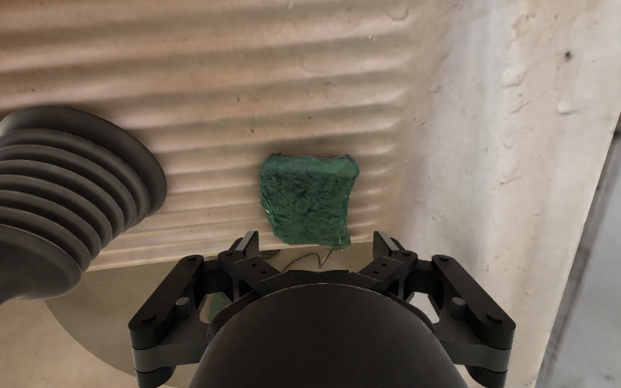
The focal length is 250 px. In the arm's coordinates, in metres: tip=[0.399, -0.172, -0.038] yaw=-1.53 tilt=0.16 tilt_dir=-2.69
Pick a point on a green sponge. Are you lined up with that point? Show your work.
Green sponge: at (294, 203)
Where the gripper would land: (312, 221)
Offset right in the picture ≈ -0.015 m
Offset up in the picture ≈ 0.019 m
Picture right, in the arm's axes = (cos(yaw), sin(yaw)) = (cos(-1.53), sin(-1.53)) = (0.041, -0.999)
Picture up, in the arm's axes = (-sin(yaw), cos(yaw)) = (0.999, 0.041)
Move = offset right * picture right + offset up * picture up = -0.015 * (0.041, -0.999) + 0.019 * (0.999, 0.041) = (0.018, 0.016) m
Target = tip + move = (0.399, -0.172) + (0.018, 0.016) = (0.417, -0.156) m
Length of the move = sqrt(0.018^2 + 0.016^2) = 0.024 m
Lined up (within 0.02 m)? 0.024 >= 0.02, so no
